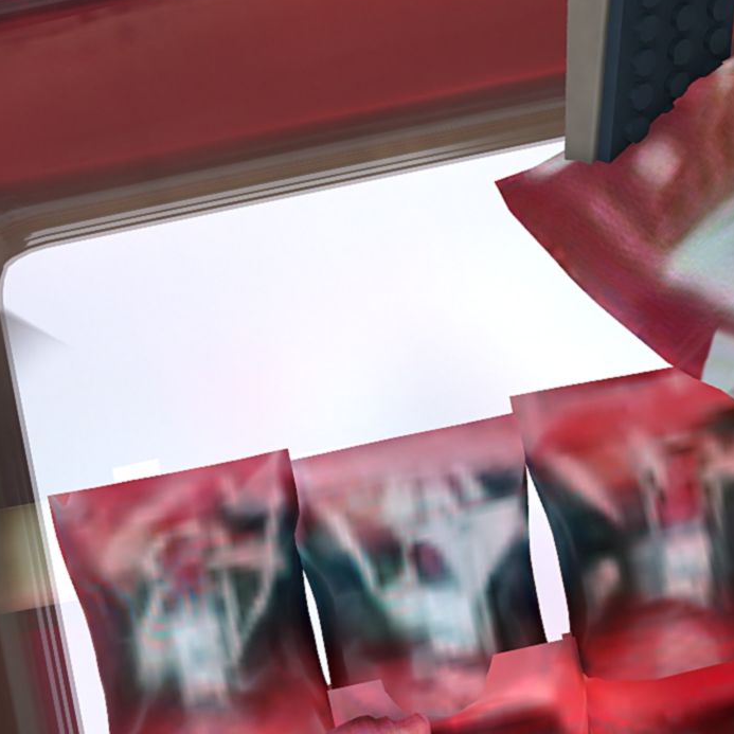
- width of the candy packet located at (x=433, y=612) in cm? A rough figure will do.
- 4 cm
